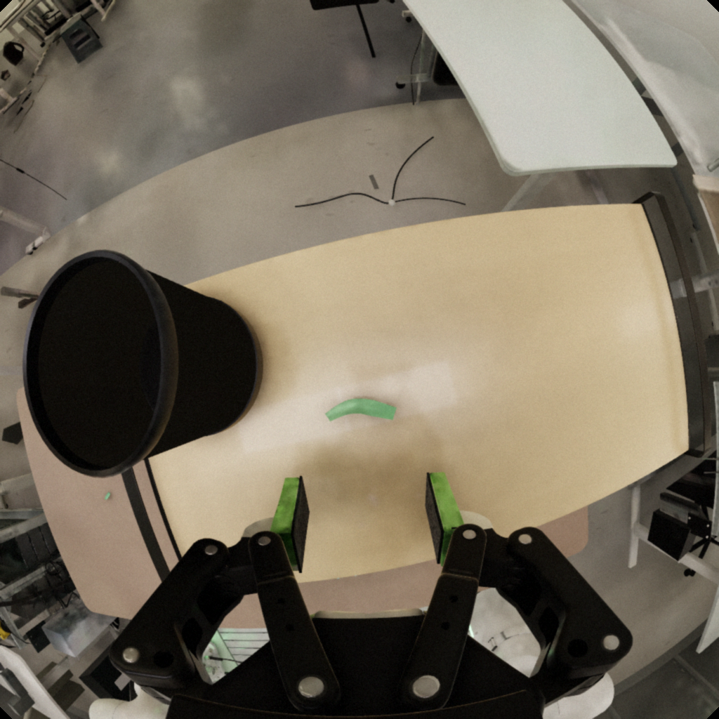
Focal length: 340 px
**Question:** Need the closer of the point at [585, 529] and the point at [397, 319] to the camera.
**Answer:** The point at [397, 319].

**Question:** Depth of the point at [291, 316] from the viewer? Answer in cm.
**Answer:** About 18.8 cm.

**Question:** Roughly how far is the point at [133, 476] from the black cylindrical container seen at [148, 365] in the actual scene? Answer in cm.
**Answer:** About 6.8 cm.

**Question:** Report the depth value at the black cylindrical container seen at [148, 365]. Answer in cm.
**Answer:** About 18.0 cm.

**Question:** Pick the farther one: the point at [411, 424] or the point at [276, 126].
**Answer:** The point at [276, 126].

